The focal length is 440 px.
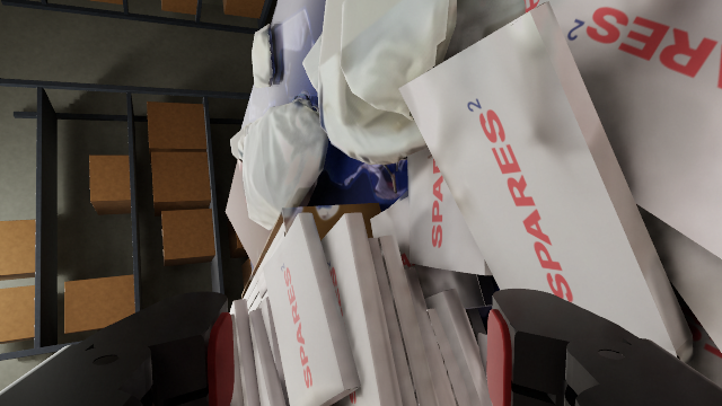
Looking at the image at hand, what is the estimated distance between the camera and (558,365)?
129mm

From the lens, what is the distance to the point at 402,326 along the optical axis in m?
0.419

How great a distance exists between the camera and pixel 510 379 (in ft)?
0.457

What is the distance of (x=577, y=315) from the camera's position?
148mm

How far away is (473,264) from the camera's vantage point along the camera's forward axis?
369 millimetres

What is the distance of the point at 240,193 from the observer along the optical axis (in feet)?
4.599

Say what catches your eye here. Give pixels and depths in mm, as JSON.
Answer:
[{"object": "bag", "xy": [276, 142], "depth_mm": 748}, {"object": "white box", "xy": [537, 224], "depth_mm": 281}]

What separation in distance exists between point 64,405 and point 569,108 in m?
0.224

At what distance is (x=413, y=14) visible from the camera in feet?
1.087

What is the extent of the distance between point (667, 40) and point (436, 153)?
15.7 centimetres

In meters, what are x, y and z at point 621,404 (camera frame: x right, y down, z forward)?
(0.055, 0.042, 0.091)

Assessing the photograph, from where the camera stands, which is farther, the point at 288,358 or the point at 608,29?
the point at 288,358

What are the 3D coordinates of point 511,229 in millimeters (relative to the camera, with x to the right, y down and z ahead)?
(106, 19, 306)

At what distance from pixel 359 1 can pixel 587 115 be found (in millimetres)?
270

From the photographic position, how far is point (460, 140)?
30.4 cm

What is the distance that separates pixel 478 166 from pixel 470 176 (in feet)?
0.047

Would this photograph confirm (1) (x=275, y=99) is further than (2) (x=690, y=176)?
Yes

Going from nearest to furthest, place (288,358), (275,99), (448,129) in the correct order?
(448,129) → (288,358) → (275,99)
